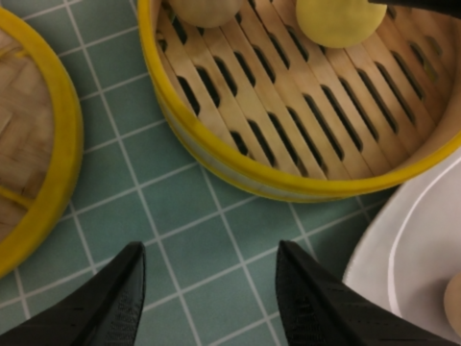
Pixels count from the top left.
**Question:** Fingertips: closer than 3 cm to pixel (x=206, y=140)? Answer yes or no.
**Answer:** No

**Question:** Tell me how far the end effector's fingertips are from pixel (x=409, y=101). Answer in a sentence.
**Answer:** Measured at the fingertips, my distance to pixel (x=409, y=101) is 18.2 cm.

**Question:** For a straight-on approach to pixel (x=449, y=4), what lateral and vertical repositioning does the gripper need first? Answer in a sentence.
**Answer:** Getting the TCP in line with pixel (x=449, y=4) takes 9.8 cm to the right and 9.2 cm up.

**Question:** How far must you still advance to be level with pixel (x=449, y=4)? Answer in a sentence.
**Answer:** The approach depth from the fingertips to pixel (x=449, y=4) is about 4.1 cm.

